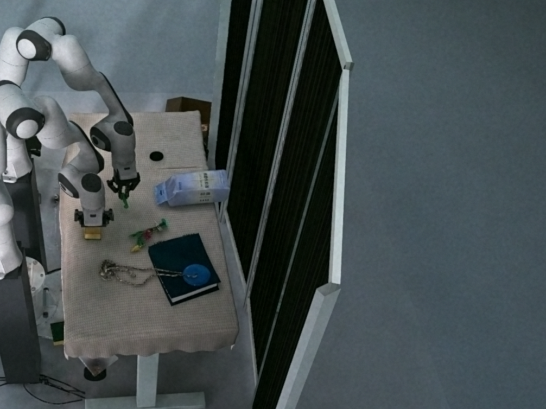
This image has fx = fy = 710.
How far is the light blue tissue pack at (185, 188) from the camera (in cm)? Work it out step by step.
Actual size ≈ 29.9 cm
Edge pixels: (155, 191), (228, 184)
Apparent size = √((228 − 155)² + (191 − 184)²) = 73 px
Depth = focal length × actual size / apparent size = 710 × 29.9 / 73 = 290.8 cm
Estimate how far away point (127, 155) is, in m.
2.55
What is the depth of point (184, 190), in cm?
279.0
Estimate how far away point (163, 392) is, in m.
3.13
